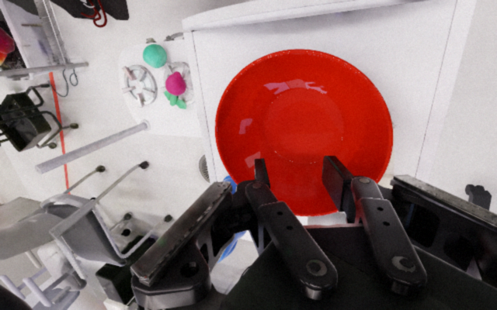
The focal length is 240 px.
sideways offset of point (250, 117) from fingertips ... 3 cm left
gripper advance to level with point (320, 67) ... 6 cm
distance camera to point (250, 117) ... 26 cm
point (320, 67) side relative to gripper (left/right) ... right
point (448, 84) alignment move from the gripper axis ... 13 cm right, 5 cm up
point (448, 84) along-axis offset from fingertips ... 5 cm
